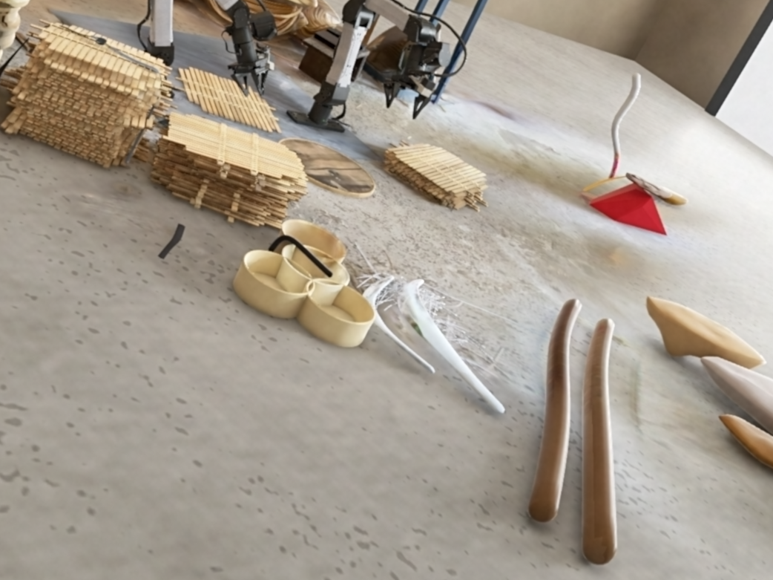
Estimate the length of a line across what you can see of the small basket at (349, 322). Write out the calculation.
Real size ≈ 14.9 cm
Edge pixels: (304, 298), (367, 329)
Apparent size = √((367 - 304)² + (329 - 298)²) = 70 px
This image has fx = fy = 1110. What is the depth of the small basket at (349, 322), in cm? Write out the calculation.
Distance = focal length × real size / apparent size = 1110 × 14.9 / 70 = 236.3 cm
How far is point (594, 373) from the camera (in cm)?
267.2
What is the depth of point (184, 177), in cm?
260.1
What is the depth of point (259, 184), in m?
2.554
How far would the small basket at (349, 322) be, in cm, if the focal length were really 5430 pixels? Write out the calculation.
Distance = focal length × real size / apparent size = 5430 × 14.9 / 70 = 1155.8 cm
